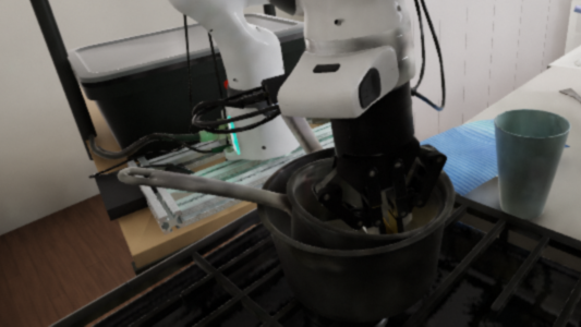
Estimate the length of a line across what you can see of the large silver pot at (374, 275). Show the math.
Actual size: about 15.0 cm
Edges: (282, 268), (441, 239)
Size in pixels = sqrt((441 - 282)^2 + (268 - 239)^2) = 162 px
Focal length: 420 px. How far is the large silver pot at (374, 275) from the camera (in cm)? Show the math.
Distance from the camera = focal length * actual size / size in pixels = 420 * 15.0 / 162 = 38.9 cm
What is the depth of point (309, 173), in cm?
46.3
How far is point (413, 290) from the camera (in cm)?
38.7
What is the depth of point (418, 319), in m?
0.395
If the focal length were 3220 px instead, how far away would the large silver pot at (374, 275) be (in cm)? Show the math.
Distance from the camera = focal length * actual size / size in pixels = 3220 * 15.0 / 162 = 298.1 cm
